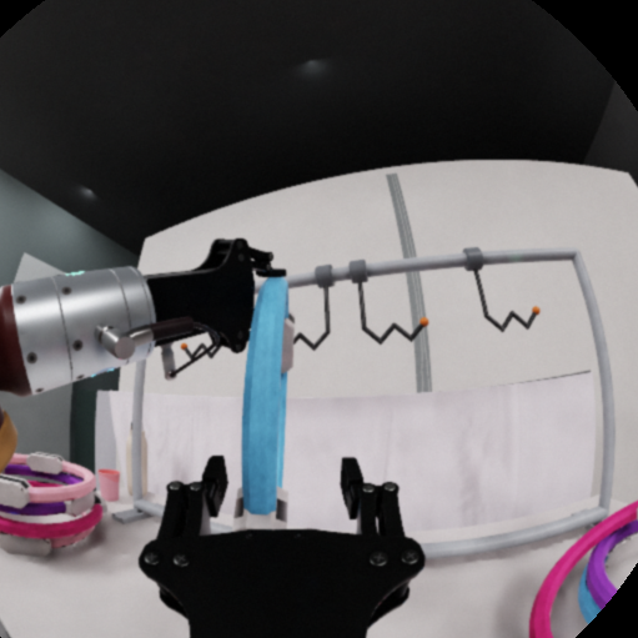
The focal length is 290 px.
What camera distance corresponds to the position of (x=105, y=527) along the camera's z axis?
13.44 inches

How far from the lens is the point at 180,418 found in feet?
2.456

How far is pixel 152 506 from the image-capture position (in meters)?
0.438

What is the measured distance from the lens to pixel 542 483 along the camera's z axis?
45.4 centimetres

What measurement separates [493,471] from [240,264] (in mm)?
668

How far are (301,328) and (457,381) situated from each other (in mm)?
545

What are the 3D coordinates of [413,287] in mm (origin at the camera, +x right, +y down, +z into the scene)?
(318, -106, 923)

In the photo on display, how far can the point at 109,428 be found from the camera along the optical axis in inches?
44.97

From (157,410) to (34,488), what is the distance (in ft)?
1.948

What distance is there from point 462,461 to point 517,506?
202 millimetres

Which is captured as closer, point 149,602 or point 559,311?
point 149,602

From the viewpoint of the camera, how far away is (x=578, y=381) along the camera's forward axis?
494 mm

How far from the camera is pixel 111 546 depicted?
28.3 cm

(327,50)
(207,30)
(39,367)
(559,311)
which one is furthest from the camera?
(327,50)

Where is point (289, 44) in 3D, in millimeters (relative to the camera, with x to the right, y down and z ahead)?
(-110, -1583, 1106)

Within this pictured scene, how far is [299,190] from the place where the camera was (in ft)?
3.938

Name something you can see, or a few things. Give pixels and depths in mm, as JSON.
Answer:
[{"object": "blue ring", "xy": [257, 451], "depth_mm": 153}, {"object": "light pink ring", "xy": [18, 496], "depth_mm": 169}, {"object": "rack", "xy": [523, 537], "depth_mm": 268}, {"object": "dark pink ring", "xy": [95, 513], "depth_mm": 297}]

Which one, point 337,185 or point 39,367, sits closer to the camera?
point 39,367
